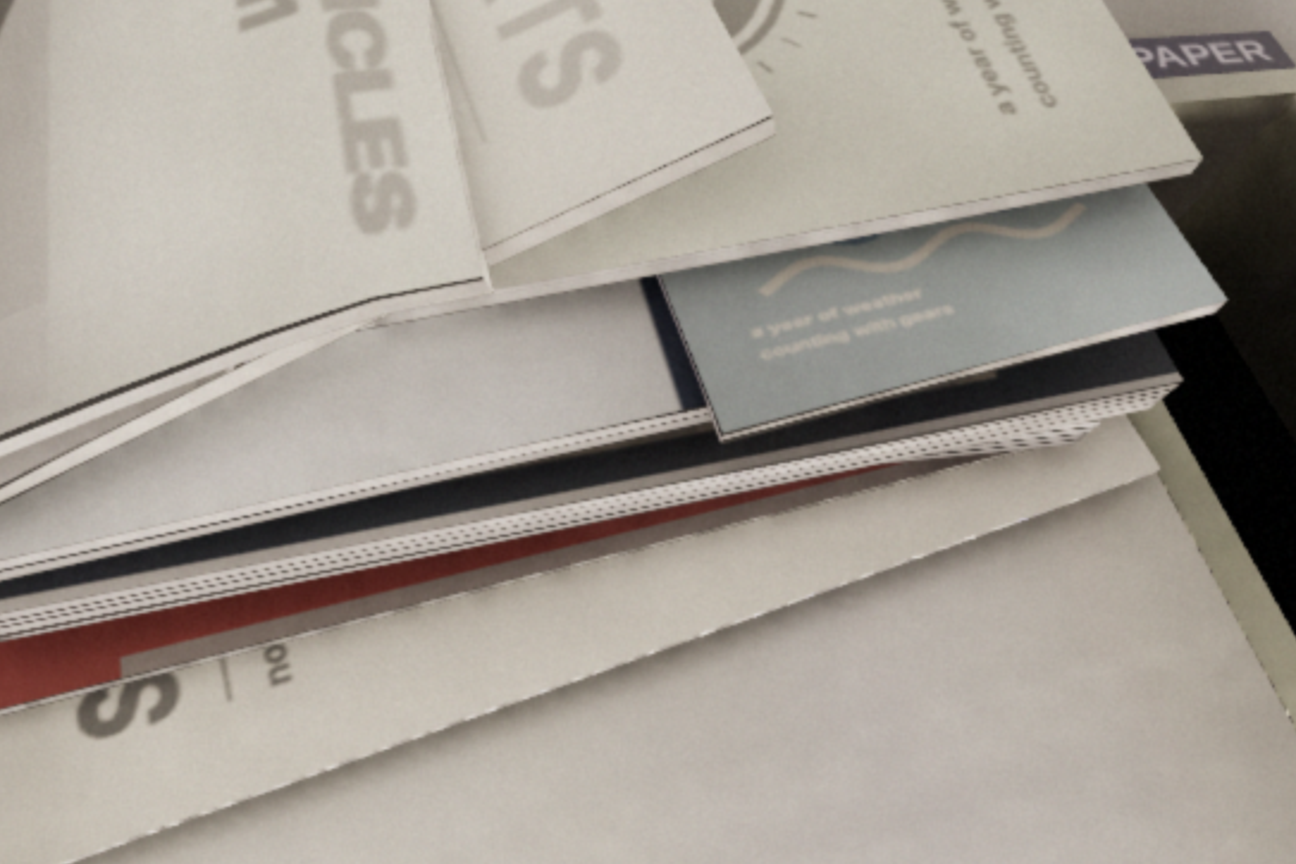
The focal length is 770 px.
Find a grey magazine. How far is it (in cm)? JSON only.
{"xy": [650, 72], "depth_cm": 13.2}
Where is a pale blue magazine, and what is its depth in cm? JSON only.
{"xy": [1084, 254], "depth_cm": 18.4}
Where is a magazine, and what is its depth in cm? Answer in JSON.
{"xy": [285, 693], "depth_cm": 17.8}
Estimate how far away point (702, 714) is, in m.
0.198
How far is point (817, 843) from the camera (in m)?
0.190
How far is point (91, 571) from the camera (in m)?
0.152
